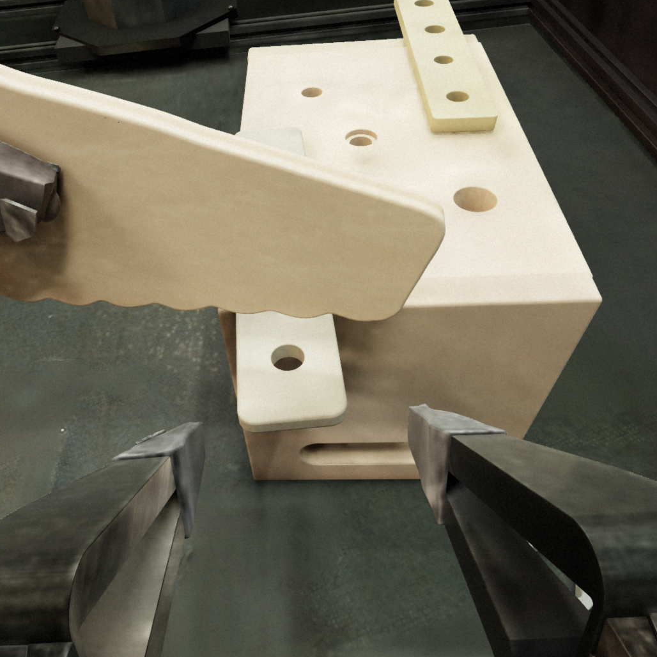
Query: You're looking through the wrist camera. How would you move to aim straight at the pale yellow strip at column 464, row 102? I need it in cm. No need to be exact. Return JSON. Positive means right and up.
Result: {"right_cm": 8, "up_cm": 7}
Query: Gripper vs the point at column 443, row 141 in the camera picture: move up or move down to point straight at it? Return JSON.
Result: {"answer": "up"}
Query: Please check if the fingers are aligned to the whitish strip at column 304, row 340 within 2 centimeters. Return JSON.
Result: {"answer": true}
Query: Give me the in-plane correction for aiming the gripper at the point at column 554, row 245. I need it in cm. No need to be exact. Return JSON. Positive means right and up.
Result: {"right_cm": 9, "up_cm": 3}
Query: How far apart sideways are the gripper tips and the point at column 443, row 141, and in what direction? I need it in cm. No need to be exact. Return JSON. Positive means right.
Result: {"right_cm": 7}
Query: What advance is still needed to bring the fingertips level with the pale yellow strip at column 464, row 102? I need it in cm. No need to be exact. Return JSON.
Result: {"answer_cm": 15}
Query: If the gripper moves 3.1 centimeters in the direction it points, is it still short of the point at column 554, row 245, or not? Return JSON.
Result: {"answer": true}
